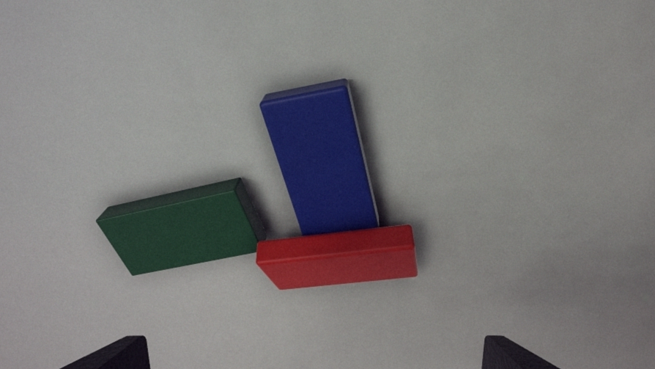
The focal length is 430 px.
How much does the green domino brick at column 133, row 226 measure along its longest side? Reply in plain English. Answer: I'd guess 4.3 cm.
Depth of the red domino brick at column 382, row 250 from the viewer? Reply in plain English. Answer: It's roughly 10.9 cm from the lens.
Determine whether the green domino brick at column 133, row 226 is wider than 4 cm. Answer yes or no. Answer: No.
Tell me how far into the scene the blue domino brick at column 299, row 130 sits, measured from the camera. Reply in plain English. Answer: Approximately 10.3 cm.
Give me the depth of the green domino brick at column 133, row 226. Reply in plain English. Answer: 11.9 cm.
